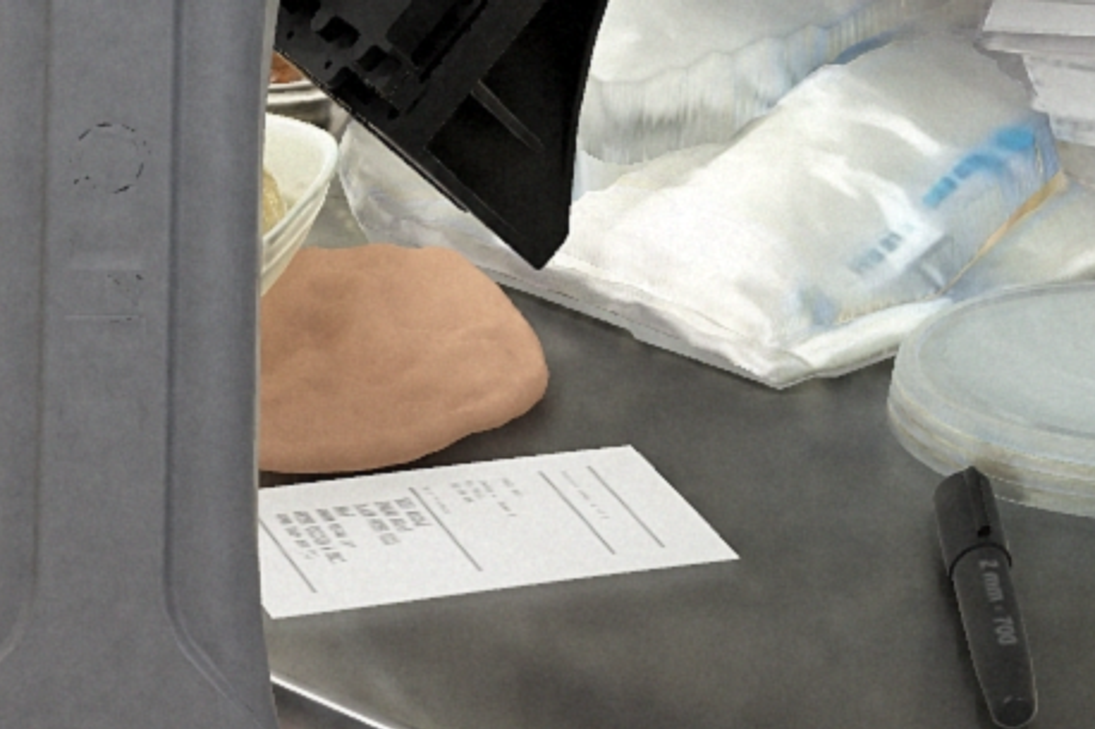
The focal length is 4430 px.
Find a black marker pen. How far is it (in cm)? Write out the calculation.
Position in the image: (979, 615)
Edges: (968, 645), (1025, 631)
Size in the image = √((1025 − 968)² + (645 − 631)²) = 59 px
Actual size ≈ 1.5 cm
Distance = focal length × actual size ÷ size in the image = 4430 × 1.5 ÷ 59 = 112.6 cm
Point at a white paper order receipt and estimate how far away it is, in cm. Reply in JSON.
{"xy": [606, 488], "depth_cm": 121.7}
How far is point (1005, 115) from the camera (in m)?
1.376
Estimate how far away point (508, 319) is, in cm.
130.6
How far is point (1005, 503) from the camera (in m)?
1.222
